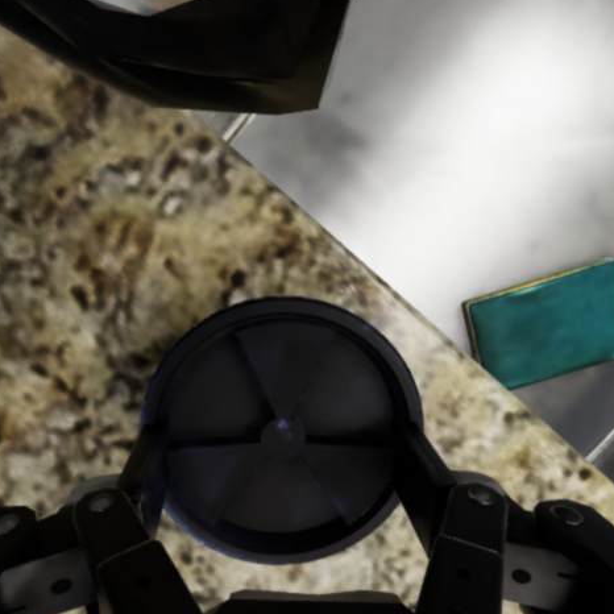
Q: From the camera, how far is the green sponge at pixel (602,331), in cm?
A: about 35.1 cm
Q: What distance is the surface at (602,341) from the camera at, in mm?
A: about 352 mm
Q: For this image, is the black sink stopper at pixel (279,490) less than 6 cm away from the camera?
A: no
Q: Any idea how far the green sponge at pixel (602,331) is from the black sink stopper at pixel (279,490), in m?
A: about 0.309 m
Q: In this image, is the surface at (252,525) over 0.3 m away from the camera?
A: no
